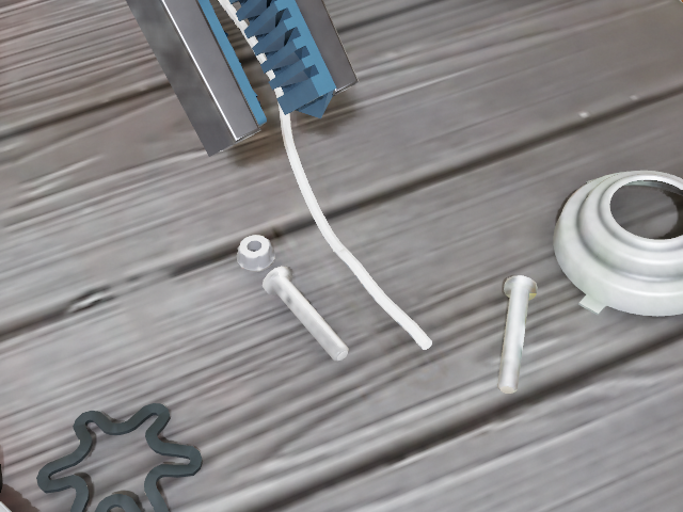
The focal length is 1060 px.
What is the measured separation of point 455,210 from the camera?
0.855 ft

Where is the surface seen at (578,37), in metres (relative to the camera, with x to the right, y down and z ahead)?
(0.068, -0.062, 0.304)

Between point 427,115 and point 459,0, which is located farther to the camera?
point 459,0

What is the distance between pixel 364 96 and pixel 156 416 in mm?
112

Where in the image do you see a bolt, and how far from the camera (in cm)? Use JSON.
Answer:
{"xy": [290, 294], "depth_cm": 23.9}

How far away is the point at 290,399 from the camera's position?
8.91 inches

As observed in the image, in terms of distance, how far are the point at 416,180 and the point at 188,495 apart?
0.100 metres

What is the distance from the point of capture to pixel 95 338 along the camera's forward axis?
0.240 m

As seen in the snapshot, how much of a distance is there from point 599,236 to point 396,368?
5.4cm

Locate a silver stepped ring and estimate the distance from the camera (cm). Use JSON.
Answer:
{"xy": [635, 282], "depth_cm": 23.3}

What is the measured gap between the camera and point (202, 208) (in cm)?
26.6

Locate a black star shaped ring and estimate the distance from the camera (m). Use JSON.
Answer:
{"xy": [195, 465], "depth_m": 0.215}

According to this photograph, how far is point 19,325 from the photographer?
24.4 centimetres

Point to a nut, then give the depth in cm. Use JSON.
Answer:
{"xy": [258, 252], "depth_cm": 24.9}

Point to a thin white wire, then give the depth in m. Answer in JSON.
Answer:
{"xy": [352, 262], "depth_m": 0.245}

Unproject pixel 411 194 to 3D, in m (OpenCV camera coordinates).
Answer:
(0.017, -0.015, 0.265)

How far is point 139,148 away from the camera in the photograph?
0.282 meters

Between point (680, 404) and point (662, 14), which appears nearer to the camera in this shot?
point (680, 404)

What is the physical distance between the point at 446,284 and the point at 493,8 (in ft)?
0.356

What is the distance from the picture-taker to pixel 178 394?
22.9 centimetres

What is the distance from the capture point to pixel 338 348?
0.229m

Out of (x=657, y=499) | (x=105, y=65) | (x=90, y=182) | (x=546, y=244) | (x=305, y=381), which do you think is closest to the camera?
(x=657, y=499)
